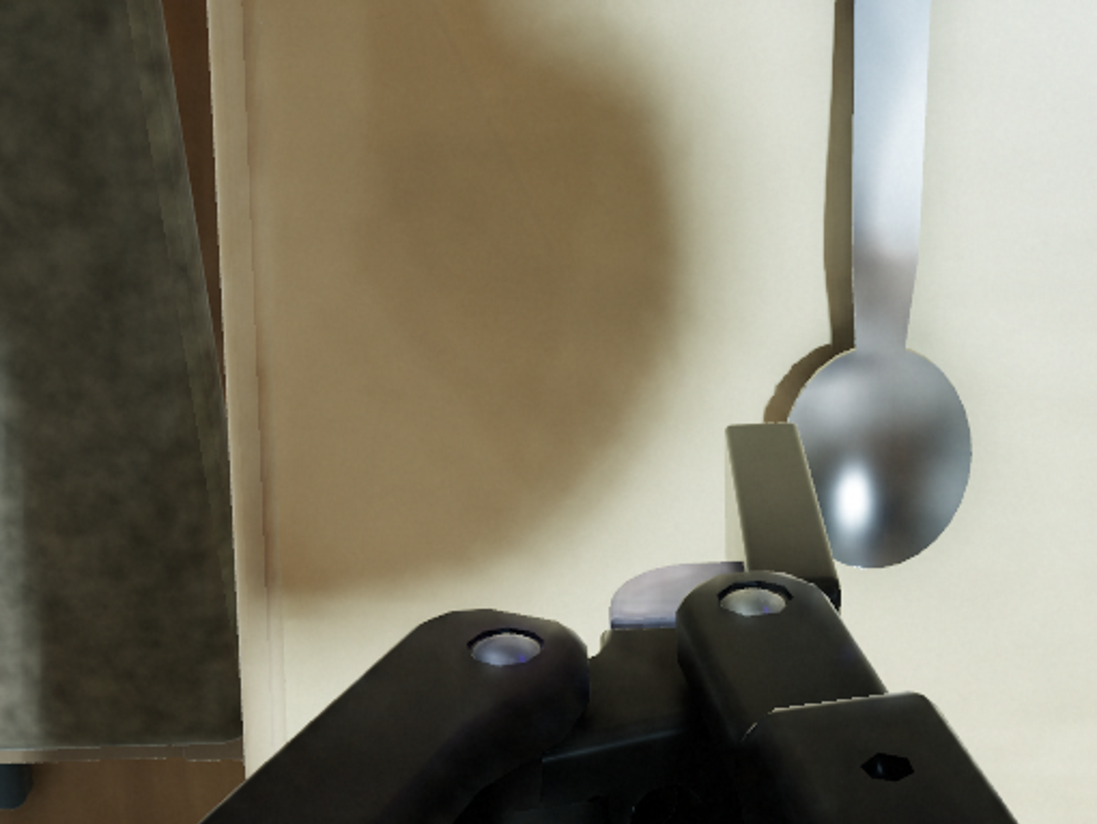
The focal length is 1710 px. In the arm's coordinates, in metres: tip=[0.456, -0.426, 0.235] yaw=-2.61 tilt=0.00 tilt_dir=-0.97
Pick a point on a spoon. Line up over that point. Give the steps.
Spoon: pixel (887, 500)
Where the gripper would land: (836, 193)
Gap right in the image ≈ 0.011 m
Gap up in the image ≈ -0.055 m
Image right, in the arm's axes = (cos(yaw), sin(yaw)) = (cos(-2.61), sin(-2.61)) = (-0.862, -0.507)
Image up, in the arm's axes = (-sin(yaw), cos(yaw)) = (0.507, -0.862)
Move = gap right * image right + gap up * image up = 0.011 * (-0.862, -0.507) + (-0.055) * (0.507, -0.862) = (-0.037, 0.042) m
New position = tip + move = (0.456, -0.426) + (-0.037, 0.042) = (0.419, -0.384) m
Length of the move = sqrt((-0.037)^2 + 0.042^2) = 0.056 m
Lined up before the move (within 0.02 m)? 0.056 >= 0.02, so no
